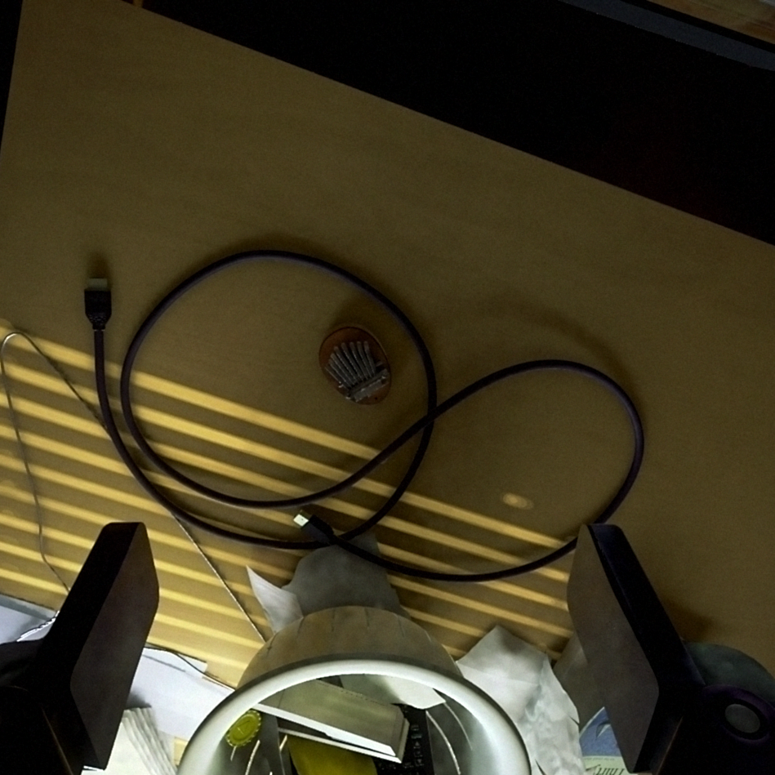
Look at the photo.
Does pointing the jaws straight at pixel (322, 621) require an upward or a downward shift in the gripper camera image?
down
Where does the coiled cable @ (96, 306) sit, left or right, with respect to the gripper?
left
What's the approach-axis offset to pixel (350, 481) from the fingertips?
33.4 centimeters
teleop check: sideways distance from claw to pixel (167, 468)?
left by 16.2 centimeters
Based on this wrist cam shot, is pixel (322, 621) left of where the TCP is now? Reply YES or NO.
YES
